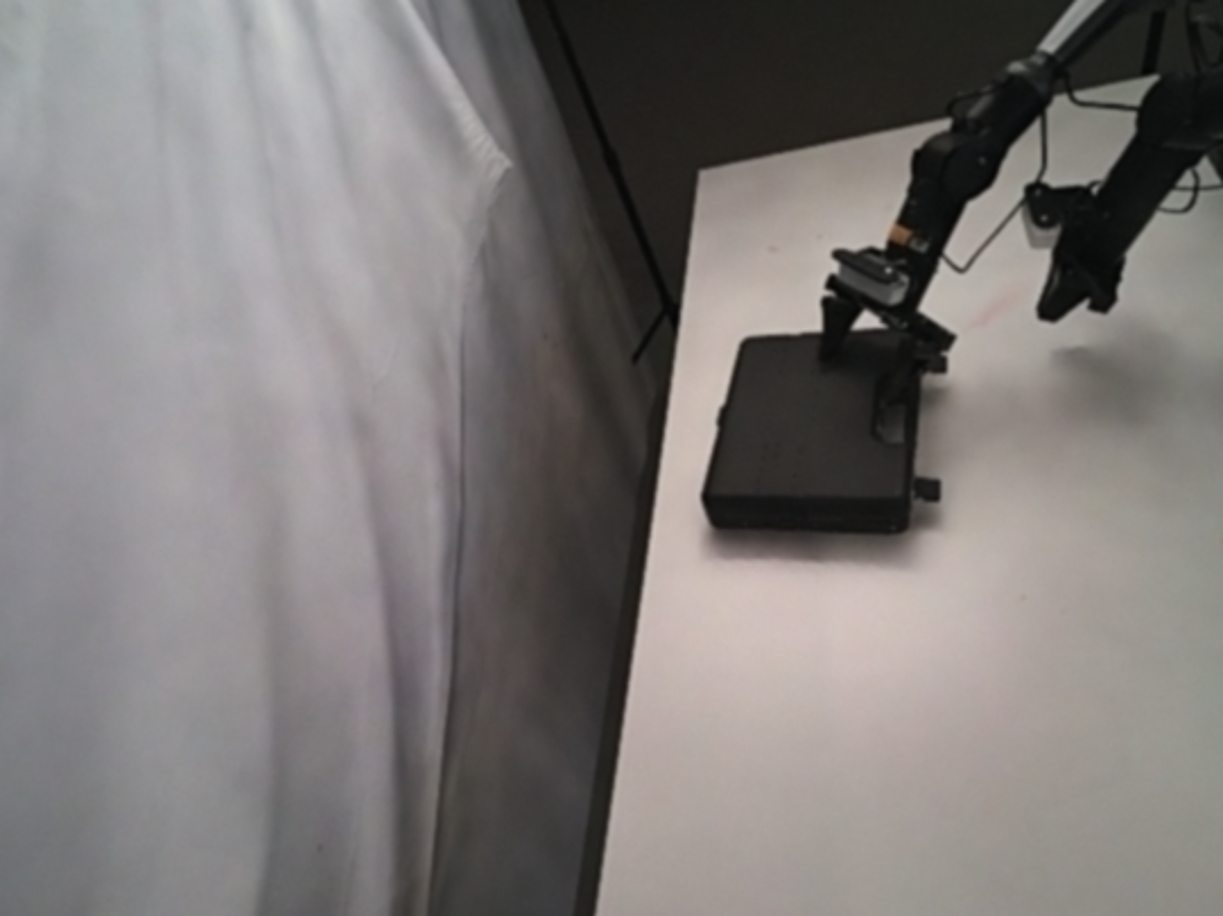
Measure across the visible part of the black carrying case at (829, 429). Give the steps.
Real size: about 21.5 cm
Endpoints: (716, 426), (917, 433)
Apparent size = sqrt((917 - 716)^2 + (433 - 426)^2) = 201 px
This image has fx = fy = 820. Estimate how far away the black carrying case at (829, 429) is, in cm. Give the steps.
Depth = focal length * real size / apparent size = 820 * 21.5 / 201 = 87.7 cm
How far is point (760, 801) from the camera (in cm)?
70.7
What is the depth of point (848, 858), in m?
0.66
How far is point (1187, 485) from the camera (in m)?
0.78
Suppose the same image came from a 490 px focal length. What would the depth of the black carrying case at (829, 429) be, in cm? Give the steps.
Depth = focal length * real size / apparent size = 490 * 21.5 / 201 = 52.4 cm
